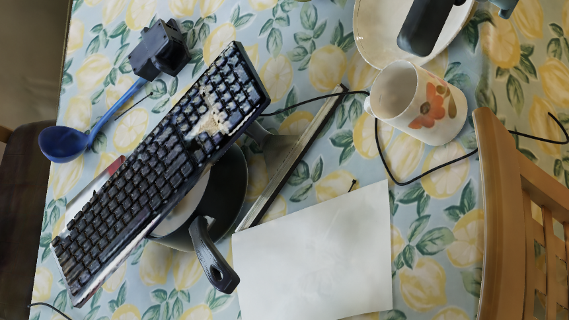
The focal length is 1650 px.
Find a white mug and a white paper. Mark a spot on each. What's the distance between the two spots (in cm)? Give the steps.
White mug: at (404, 98), depth ≈ 213.9 cm
White paper: at (306, 268), depth ≈ 222.2 cm
Gap across the image ≈ 25.8 cm
Depth gap = 222.2 - 213.9 = 8.3 cm
Distance = sqrt(gap across the image^2 + depth gap^2) = sqrt(25.8^2 + 8.3^2) = 27.1 cm
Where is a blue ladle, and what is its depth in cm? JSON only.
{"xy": [59, 143], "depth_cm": 271.0}
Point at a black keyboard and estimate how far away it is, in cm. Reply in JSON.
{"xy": [131, 212], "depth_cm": 238.5}
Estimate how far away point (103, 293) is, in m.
2.529
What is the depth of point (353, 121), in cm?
225.8
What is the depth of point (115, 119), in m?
2.657
